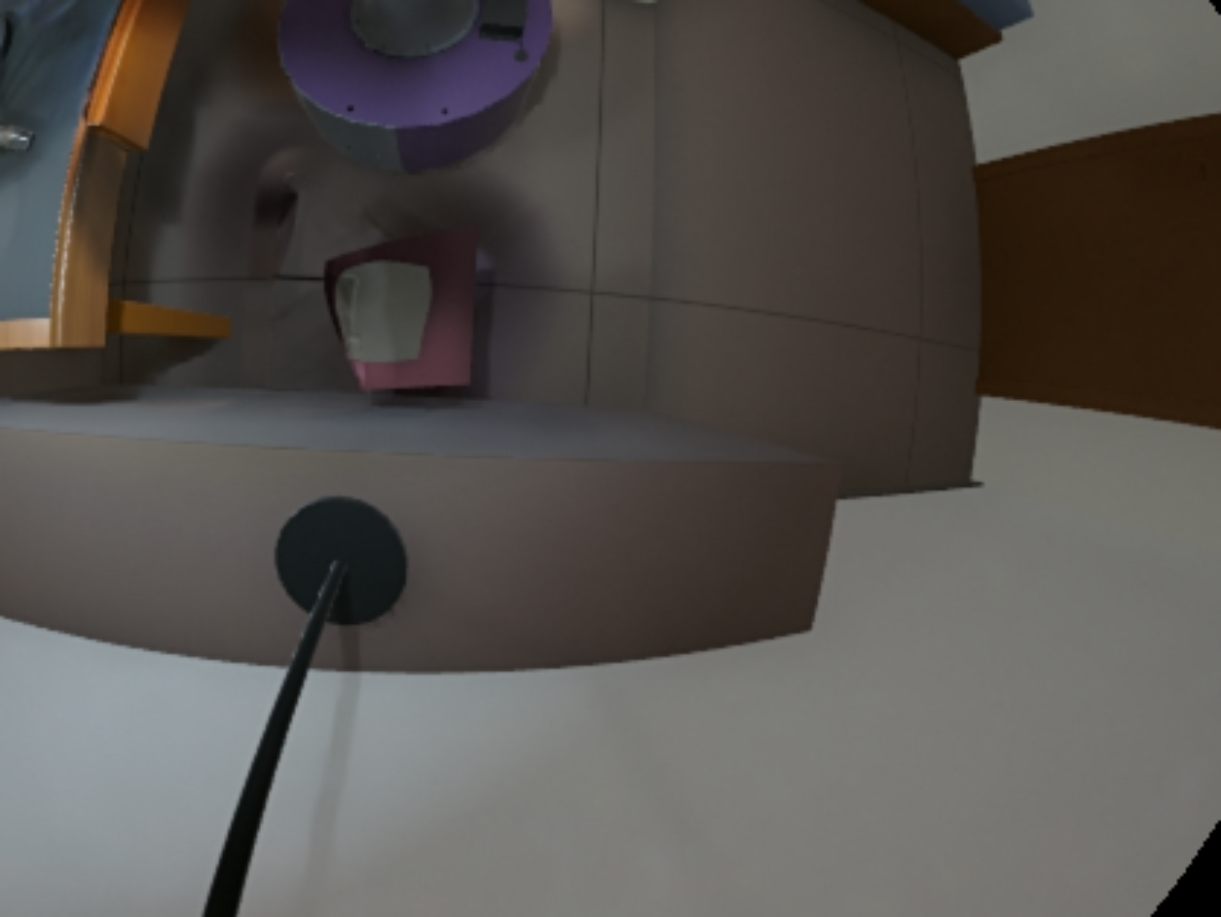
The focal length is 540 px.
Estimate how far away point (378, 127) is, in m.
0.846
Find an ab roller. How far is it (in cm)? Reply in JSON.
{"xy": [24, 135], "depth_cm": 32.7}
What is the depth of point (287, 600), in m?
0.503
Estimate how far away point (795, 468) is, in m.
0.618
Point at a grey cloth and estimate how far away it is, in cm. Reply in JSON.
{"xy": [389, 299], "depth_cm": 76.5}
